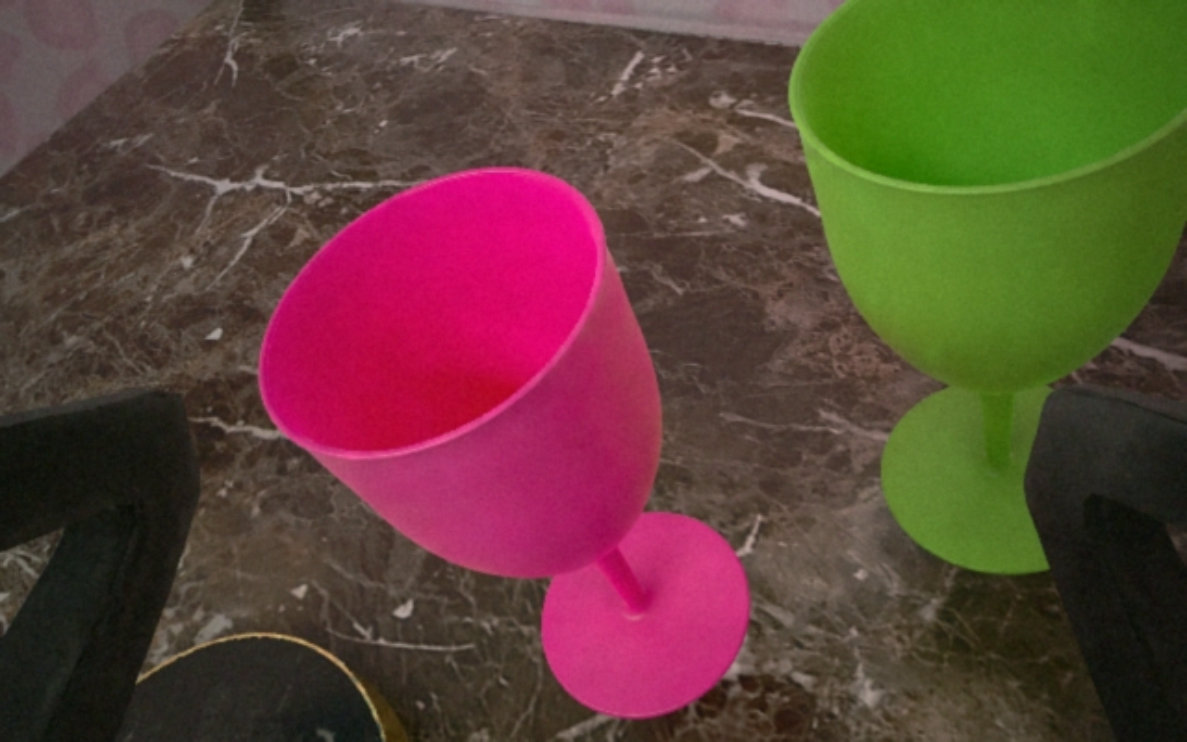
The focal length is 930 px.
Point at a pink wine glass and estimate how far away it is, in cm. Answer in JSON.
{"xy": [544, 431], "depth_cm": 18.6}
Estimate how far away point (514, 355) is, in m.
0.270
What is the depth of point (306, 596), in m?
0.377
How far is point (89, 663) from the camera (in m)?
0.083
